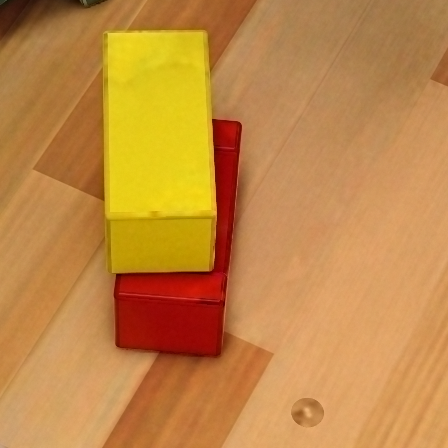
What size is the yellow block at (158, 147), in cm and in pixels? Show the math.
Physical size: about 6.6 cm
Opposite edges: (157, 30), (161, 272)
Apparent size = sqrt((161 - 157)^2 + (272 - 30)^2) = 242 px
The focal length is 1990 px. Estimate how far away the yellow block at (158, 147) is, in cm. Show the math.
Depth = focal length * physical size / apparent size = 1990 * 6.6 / 242 = 54.3 cm
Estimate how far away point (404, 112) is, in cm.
59.8
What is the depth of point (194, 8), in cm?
61.4
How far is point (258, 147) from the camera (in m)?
0.587
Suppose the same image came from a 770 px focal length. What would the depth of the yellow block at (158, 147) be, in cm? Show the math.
Depth = focal length * physical size / apparent size = 770 * 6.6 / 242 = 21.0 cm
